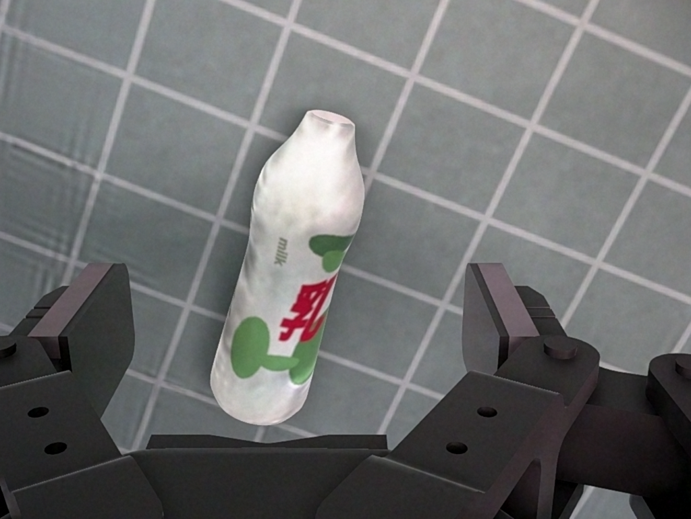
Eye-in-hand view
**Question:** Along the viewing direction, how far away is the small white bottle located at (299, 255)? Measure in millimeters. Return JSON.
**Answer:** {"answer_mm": 277}

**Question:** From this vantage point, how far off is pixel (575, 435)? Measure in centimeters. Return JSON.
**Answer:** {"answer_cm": 12.2}

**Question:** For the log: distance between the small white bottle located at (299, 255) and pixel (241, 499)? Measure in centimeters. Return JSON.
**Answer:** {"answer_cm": 18.6}

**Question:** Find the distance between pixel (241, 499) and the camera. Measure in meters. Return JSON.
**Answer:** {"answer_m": 0.093}

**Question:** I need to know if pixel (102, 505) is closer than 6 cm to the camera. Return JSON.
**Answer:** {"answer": false}

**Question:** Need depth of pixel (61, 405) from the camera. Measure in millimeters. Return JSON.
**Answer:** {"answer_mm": 100}

